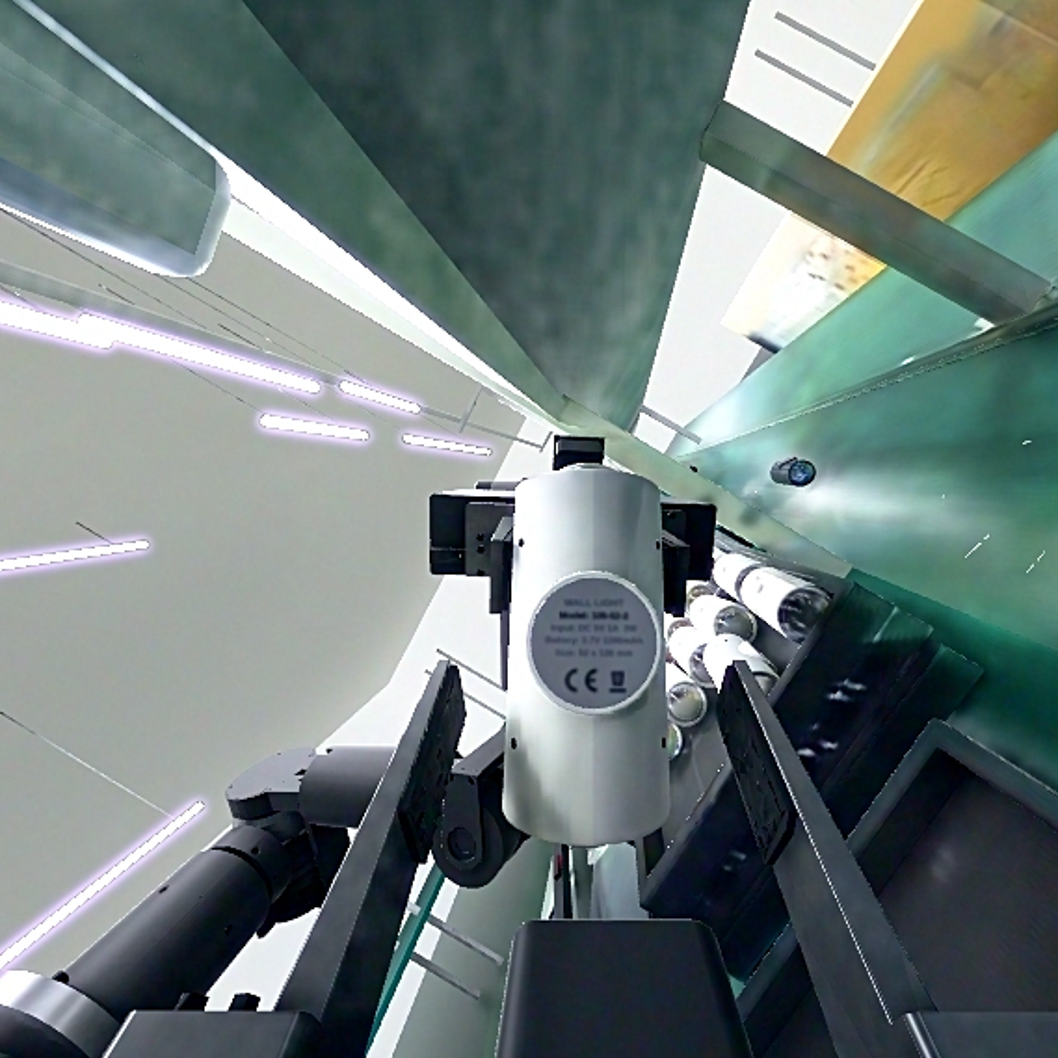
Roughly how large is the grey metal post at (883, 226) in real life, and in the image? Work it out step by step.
True size ≈ 42.5 cm
Edge pixels: (706, 127), (1031, 308)
Size in pixels = √((1031 - 706)² + (308 - 127)²) = 372 px
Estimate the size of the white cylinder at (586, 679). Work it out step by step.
True size ≈ 10.4 cm
Edge pixels: (586, 463), (586, 847)
Size in pixels = 847 - 463 = 384 px
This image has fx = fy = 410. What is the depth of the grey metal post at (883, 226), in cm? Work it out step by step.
Distance from the camera = focal length · true size / size in pixels = 410 · 42.5 / 372 = 46.8 cm
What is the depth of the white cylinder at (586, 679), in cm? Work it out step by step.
Distance from the camera = focal length · true size / size in pixels = 410 · 10.4 / 384 = 11.1 cm
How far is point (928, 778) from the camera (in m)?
0.279
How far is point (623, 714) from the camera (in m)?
0.115
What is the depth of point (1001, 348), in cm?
48.7
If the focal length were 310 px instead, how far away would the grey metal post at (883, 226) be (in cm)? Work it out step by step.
Distance from the camera = focal length · true size / size in pixels = 310 · 42.5 / 372 = 35.4 cm
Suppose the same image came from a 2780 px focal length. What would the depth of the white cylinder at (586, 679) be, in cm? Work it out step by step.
Distance from the camera = focal length · true size / size in pixels = 2780 · 10.4 / 384 = 75.3 cm
